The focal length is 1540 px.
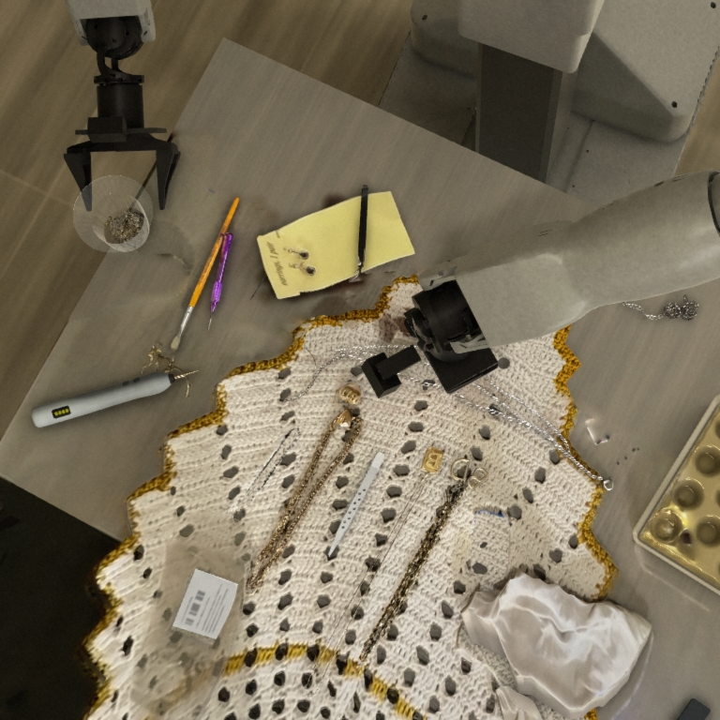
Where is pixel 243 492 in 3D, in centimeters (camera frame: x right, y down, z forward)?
(-14.1, 16.1, 186.6)

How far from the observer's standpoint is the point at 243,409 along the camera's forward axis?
1889 mm

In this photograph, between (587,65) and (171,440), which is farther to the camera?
(587,65)

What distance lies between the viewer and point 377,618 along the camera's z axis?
5.976ft

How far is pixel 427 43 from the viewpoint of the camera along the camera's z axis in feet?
8.287

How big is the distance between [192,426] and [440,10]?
3.034 feet

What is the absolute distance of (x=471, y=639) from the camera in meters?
1.804

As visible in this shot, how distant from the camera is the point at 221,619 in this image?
1.829 m

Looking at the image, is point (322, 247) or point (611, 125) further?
point (611, 125)

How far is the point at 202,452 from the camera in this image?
1880 millimetres

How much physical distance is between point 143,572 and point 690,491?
660mm

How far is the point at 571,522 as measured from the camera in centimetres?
183.2

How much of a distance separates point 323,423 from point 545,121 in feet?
2.092

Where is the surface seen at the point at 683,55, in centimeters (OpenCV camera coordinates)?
(51.0, -47.9, 242.9)

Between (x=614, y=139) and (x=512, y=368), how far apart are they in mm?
797

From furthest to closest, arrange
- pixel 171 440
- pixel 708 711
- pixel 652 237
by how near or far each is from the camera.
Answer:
pixel 171 440, pixel 708 711, pixel 652 237

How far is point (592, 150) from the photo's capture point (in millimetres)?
2540
